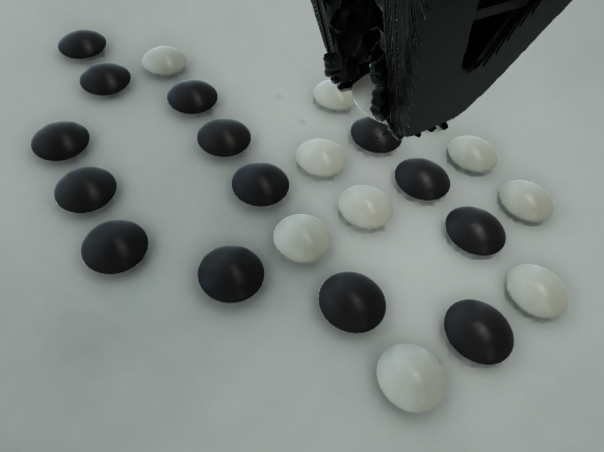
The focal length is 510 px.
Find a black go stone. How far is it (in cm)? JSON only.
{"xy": [253, 176], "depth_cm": 15.7}
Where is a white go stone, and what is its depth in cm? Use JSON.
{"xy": [153, 61], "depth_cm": 19.2}
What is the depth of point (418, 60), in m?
0.068
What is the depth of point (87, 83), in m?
0.183
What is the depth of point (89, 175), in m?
0.153
